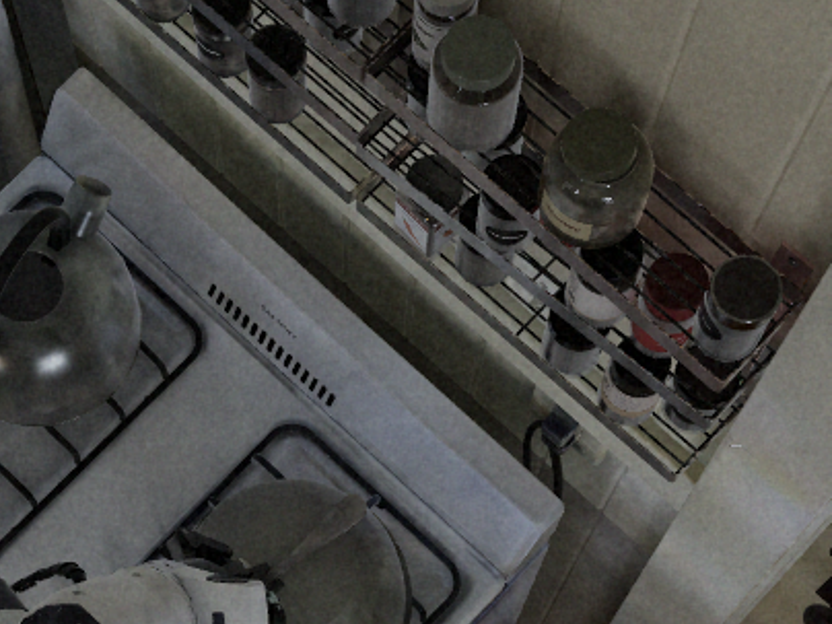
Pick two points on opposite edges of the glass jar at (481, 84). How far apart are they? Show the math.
Physical size ≈ 5.7 cm
Opposite edges: (428, 79), (521, 89)
Size in the image = sqrt((521 - 428)^2 + (89 - 79)^2) = 94 px
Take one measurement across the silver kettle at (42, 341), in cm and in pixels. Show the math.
Physical size ≈ 20.0 cm
Opposite edges: (9, 212), (63, 423)
Size in the image = sqrt((63 - 9)^2 + (423 - 212)^2) = 218 px
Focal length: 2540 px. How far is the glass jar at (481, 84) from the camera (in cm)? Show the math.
Distance from the camera = focal length * physical size / size in the image = 2540 * 5.7 / 94 = 154.0 cm
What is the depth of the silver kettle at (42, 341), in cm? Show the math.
Distance from the camera = focal length * physical size / size in the image = 2540 * 20.0 / 218 = 233.0 cm
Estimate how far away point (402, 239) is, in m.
1.875
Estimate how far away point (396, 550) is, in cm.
227.2
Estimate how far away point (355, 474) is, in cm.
234.3
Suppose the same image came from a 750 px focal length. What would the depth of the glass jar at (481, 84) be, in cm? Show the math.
Distance from the camera = focal length * physical size / size in the image = 750 * 5.7 / 94 = 45.5 cm
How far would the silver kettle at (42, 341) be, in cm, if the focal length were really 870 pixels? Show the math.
Distance from the camera = focal length * physical size / size in the image = 870 * 20.0 / 218 = 79.8 cm
